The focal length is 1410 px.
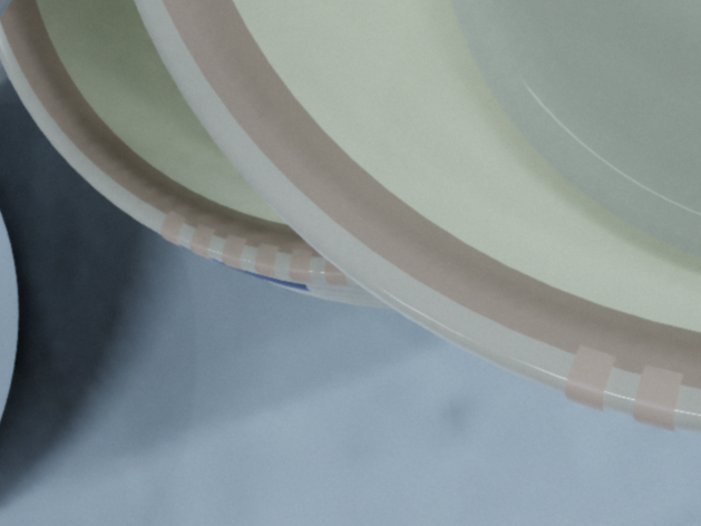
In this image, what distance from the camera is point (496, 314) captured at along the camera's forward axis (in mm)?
271

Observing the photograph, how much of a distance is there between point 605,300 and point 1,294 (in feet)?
1.541

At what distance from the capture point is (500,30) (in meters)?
0.422

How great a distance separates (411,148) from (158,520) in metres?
0.390

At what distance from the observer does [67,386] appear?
713mm

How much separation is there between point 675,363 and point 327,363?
414 mm

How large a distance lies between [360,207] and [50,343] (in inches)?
18.26

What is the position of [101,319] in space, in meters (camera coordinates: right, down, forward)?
(-0.126, 0.029, 0.714)

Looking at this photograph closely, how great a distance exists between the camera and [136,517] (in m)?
0.684

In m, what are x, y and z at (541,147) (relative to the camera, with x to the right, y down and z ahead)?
(0.055, -0.033, 0.404)

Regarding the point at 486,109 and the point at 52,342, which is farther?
the point at 52,342

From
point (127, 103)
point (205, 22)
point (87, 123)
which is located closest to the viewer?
point (205, 22)

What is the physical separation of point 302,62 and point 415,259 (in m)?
0.071

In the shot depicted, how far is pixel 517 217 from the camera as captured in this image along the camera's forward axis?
13.34 inches

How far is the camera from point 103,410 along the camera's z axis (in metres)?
0.703

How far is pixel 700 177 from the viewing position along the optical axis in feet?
1.290

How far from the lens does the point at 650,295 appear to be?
306mm

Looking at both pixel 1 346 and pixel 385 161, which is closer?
pixel 385 161

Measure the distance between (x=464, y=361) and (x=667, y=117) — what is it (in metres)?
0.259

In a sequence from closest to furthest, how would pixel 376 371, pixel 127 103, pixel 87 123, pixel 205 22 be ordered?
pixel 205 22, pixel 87 123, pixel 127 103, pixel 376 371

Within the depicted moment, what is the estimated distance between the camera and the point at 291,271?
477 millimetres

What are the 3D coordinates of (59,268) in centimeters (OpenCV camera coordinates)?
(-15.1, 0.3, 72.9)
